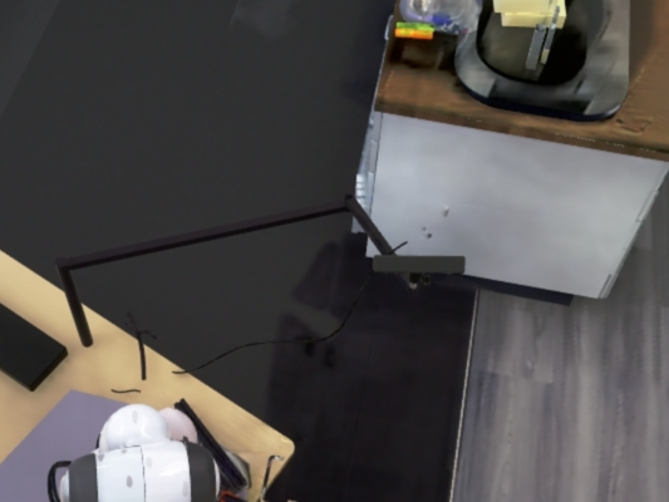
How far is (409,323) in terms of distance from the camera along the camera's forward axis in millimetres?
3199

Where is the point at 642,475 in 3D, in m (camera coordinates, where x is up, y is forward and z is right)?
(-0.672, 2.932, 0.923)

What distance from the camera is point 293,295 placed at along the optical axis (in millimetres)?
3241

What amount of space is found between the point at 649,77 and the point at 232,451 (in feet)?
4.911

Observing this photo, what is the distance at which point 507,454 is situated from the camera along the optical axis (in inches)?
116.21

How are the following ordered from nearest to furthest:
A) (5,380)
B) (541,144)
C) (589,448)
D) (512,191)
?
(5,380) → (541,144) → (512,191) → (589,448)

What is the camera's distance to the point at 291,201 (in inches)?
136.23

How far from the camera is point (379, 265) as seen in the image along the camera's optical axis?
6.123 feet

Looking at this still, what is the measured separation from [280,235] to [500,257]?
2.544 feet

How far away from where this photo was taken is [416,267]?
1.868 m

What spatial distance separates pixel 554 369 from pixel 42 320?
162.6 centimetres

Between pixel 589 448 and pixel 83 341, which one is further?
pixel 589 448

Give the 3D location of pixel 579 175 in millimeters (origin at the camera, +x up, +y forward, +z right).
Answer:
(207, 2669, 668)

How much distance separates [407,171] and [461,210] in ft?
0.728

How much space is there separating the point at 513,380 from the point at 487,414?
0.151 meters

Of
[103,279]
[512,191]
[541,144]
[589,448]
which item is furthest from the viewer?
[103,279]

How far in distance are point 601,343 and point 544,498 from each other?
0.585 metres

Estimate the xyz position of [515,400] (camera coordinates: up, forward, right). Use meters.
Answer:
(-0.468, 3.054, 0.564)

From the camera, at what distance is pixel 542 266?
3053mm

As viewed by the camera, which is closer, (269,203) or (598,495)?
(598,495)

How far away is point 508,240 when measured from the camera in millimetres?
2974

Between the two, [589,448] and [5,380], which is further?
[589,448]

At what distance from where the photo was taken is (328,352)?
3127mm
